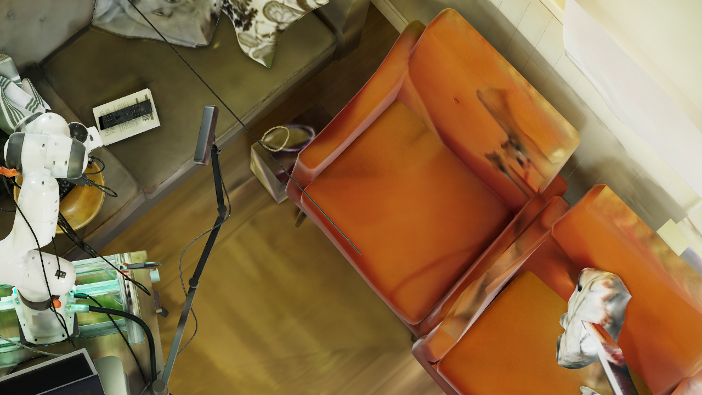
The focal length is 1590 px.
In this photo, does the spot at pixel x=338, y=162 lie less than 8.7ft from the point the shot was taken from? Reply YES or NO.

NO

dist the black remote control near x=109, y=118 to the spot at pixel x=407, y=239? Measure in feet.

3.4ft

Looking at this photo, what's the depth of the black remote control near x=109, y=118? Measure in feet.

16.8ft

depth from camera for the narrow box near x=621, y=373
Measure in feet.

15.9ft

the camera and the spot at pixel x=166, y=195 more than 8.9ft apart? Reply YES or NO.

YES

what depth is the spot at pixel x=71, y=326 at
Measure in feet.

15.1ft

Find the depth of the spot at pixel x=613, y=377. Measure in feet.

16.0ft

